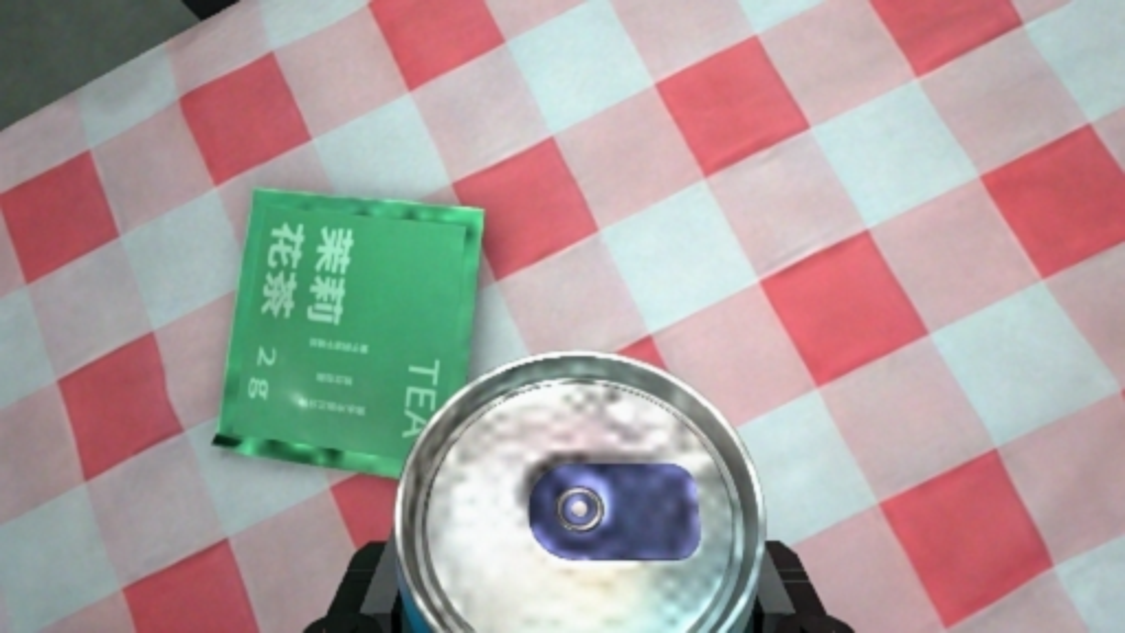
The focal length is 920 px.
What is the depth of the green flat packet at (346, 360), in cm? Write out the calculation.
True size ≈ 9.5 cm
Endpoints: (330, 468), (371, 198)
Size in the image = √((371 − 330)² + (468 − 198)²) = 273 px
Distance = focal length × true size ÷ size in the image = 920 × 9.5 ÷ 273 = 32.0 cm
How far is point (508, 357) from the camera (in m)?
0.317
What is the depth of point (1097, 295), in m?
0.296
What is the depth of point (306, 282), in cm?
32.2
